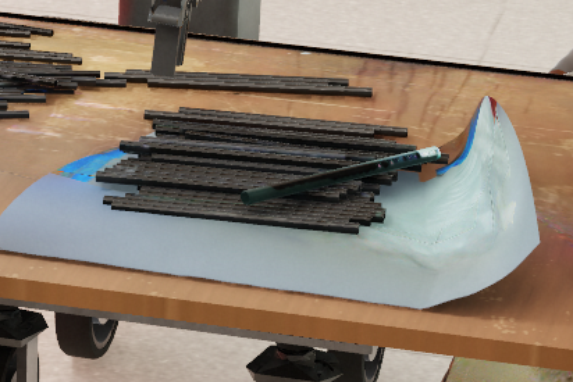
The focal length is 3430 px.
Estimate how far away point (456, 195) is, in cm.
316.8
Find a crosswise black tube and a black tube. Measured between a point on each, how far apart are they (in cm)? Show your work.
Crosswise black tube: pixel (366, 170), depth ≈ 318.5 cm
Black tube: pixel (351, 90), depth ≈ 346.0 cm
Offset in the image plane ≈ 7.9 cm
Depth offset = 346.0 − 318.5 = 27.5 cm
Total distance = √(offset in the image plane² + depth offset²) = √(7.9² + 27.5²) = 28.6 cm
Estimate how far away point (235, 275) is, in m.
3.00
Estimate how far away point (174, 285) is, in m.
2.98
